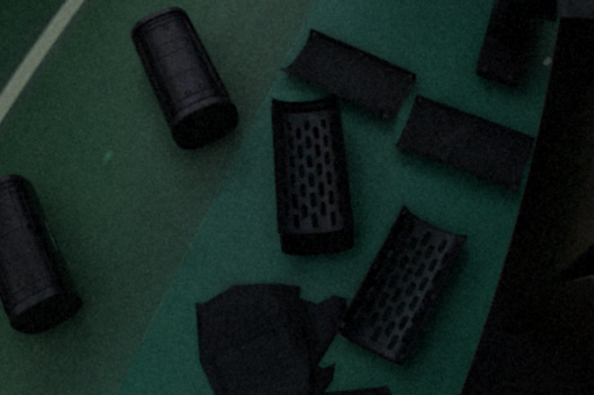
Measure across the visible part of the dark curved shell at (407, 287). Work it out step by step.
Real size ≈ 9.1 cm
Endpoints: (369, 267), (434, 301)
Size in pixels = √((434 - 369)² + (301 - 267)²) = 73 px
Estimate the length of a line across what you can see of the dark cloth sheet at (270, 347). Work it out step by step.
Real size ≈ 16.4 cm
Endpoints: (198, 351), (330, 345)
Size in pixels = √((330 - 198)² + (351 - 345)²) = 132 px
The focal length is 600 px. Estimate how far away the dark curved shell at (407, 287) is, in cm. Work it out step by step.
Depth = focal length · real size / size in pixels = 600 · 9.1 / 73 = 74.8 cm
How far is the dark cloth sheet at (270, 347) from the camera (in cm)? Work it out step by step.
Depth = focal length · real size / size in pixels = 600 · 16.4 / 132 = 74.5 cm
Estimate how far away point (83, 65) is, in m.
0.983
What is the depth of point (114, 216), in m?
0.846
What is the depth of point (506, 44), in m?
0.828
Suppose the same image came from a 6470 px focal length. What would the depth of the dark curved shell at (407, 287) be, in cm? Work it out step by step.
Depth = focal length · real size / size in pixels = 6470 · 9.1 / 73 = 806.5 cm
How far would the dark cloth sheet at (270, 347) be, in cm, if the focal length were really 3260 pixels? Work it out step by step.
Depth = focal length · real size / size in pixels = 3260 · 16.4 / 132 = 405.0 cm
